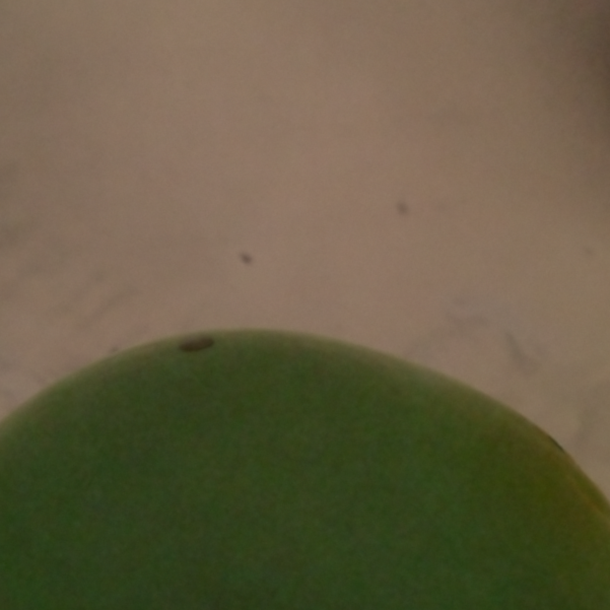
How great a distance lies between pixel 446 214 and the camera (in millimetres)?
192

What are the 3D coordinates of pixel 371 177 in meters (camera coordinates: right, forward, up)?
(0.011, 0.192, 0.020)

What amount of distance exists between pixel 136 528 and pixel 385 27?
5.59 inches

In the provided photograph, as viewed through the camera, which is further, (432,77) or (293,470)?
(432,77)

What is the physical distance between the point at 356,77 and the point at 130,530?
5.48 inches

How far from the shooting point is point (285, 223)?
0.193m

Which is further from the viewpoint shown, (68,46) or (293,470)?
(68,46)

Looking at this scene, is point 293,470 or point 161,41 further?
point 161,41

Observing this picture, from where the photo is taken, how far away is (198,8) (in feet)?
0.629

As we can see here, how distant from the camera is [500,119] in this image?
0.626ft

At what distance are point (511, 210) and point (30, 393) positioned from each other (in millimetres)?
84

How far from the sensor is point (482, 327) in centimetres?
19.3

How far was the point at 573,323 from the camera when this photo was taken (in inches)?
7.58

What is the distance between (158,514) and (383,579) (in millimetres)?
12

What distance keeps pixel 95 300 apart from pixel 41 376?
0.016m

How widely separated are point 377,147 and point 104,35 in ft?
0.157

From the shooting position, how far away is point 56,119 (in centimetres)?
19.4

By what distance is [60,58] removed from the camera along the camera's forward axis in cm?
19.3

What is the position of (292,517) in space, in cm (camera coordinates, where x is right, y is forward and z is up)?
(-0.1, 6.2, -1.1)

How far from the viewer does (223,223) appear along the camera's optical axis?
194mm

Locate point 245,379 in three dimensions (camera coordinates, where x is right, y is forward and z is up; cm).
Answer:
(-0.3, 6.9, -0.4)
